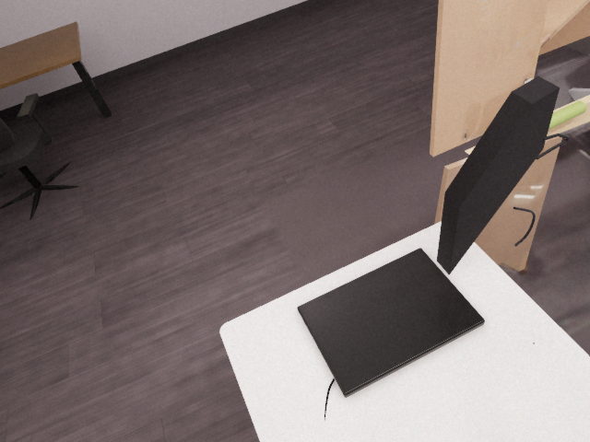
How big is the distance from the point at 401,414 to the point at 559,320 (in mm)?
1161

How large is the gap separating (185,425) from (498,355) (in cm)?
129.4

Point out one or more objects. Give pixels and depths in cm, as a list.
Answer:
- black rectangular slab [388,317]: 109.6 cm

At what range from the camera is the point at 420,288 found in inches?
44.69

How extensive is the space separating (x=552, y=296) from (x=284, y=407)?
1385 millimetres

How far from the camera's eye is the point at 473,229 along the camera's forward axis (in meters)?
0.959

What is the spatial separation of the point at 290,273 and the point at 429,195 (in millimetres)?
852

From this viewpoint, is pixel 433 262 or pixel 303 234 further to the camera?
pixel 303 234

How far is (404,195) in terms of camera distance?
2.414m

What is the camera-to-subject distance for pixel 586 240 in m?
2.002

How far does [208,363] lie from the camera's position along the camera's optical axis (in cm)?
195.7

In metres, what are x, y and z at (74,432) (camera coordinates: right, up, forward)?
(-0.923, -0.884, 1.862)

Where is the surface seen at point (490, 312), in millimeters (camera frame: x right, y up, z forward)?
(478, -224, 1087)

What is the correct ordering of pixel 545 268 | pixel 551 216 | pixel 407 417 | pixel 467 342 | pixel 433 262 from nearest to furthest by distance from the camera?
pixel 407 417, pixel 467 342, pixel 433 262, pixel 545 268, pixel 551 216

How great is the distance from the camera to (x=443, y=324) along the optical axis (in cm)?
106.1

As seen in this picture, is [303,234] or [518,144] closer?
[518,144]

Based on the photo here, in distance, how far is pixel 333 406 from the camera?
0.996m

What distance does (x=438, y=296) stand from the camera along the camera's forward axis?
3.654 feet
